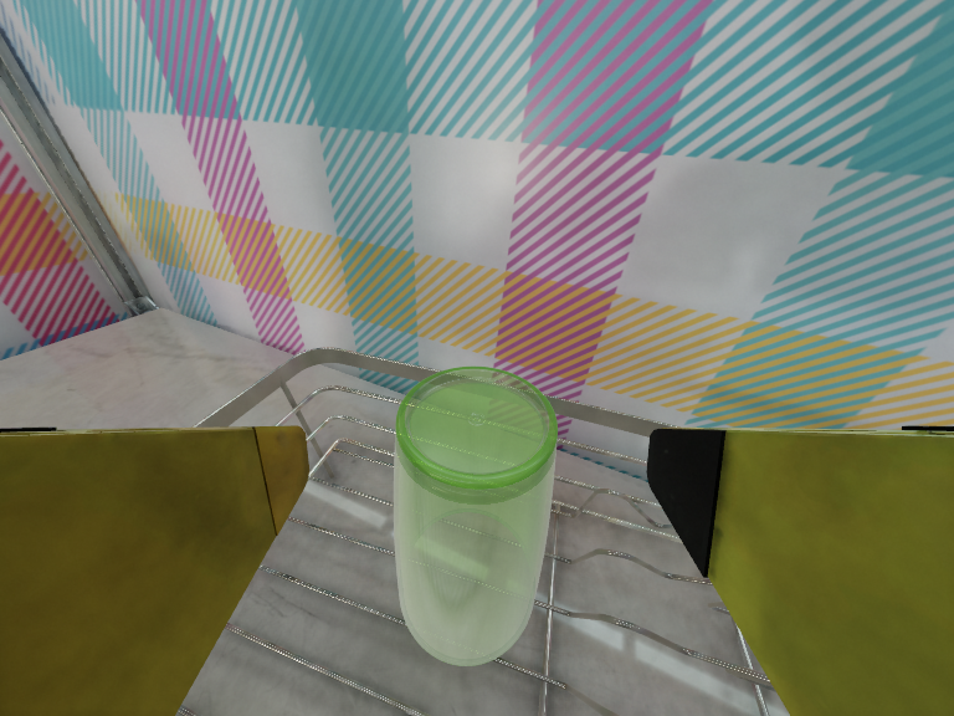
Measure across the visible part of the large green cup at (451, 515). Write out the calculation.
Actual size ≈ 6.0 cm
Edges: (393, 513), (548, 519)
Size in pixels = √((548 - 393)² + (519 - 513)²) = 155 px
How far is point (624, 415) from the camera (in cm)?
20.2
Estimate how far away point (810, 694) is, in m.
0.04
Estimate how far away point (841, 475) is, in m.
0.04
